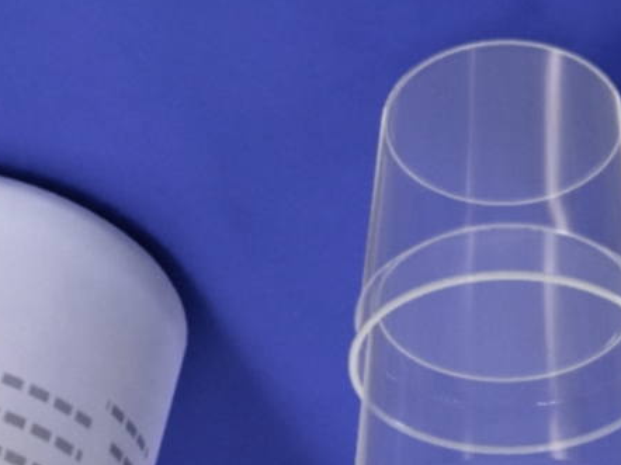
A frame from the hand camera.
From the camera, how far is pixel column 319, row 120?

0.30 metres

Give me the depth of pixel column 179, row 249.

0.34 metres

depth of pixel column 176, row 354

0.35 metres

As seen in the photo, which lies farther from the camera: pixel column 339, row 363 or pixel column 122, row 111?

pixel column 339, row 363

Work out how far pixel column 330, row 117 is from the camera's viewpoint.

0.30 metres

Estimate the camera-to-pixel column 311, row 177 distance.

0.31 metres

